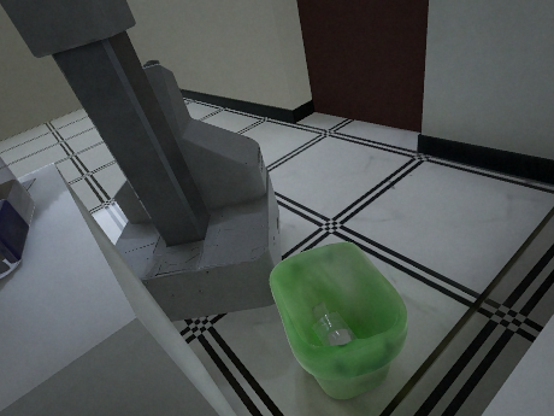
I'd like to know the width of the green bin seen at (349, 286).
=> approx. 241 mm
Q: distance between the dark blue block seen at (16, 232) and the green bin seen at (349, 286)?
=> approx. 719 mm
So how long's the green bin seen at (349, 286)?
=> approx. 349 mm
